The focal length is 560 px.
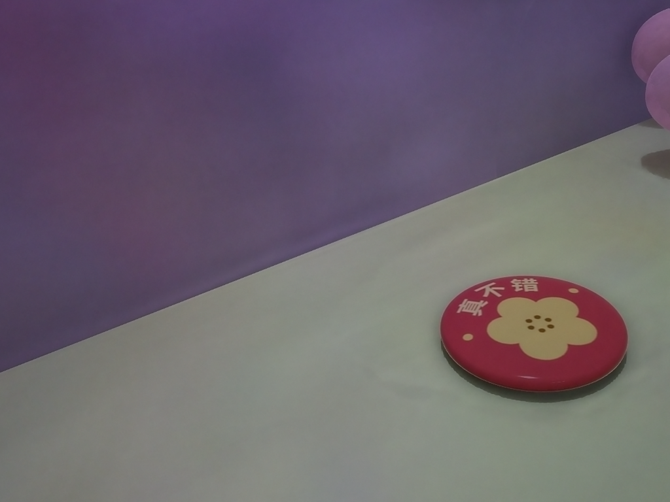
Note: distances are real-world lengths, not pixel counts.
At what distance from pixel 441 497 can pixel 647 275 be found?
107 mm

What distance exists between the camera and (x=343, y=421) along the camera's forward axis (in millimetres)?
146

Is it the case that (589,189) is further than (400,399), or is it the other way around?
(589,189)

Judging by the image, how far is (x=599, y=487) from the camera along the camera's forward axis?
119 mm

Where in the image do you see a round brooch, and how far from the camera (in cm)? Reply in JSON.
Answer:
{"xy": [519, 327], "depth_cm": 15.7}

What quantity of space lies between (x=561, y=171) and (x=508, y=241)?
69mm

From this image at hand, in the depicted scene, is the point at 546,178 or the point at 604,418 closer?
the point at 604,418

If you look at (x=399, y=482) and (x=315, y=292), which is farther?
(x=315, y=292)

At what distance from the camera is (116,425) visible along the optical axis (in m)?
0.158

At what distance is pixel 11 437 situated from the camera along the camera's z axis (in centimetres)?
16.0

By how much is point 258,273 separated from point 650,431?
141 millimetres

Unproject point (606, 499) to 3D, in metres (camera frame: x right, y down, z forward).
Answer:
(0.056, 0.052, 0.117)

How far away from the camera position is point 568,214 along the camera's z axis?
0.734 ft

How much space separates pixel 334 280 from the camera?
208 mm

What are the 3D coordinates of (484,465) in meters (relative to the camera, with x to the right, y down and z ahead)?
(0.034, 0.049, 0.128)

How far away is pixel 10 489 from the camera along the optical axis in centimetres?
14.4

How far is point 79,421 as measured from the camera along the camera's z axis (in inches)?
6.38

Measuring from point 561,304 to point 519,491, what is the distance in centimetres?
6.1
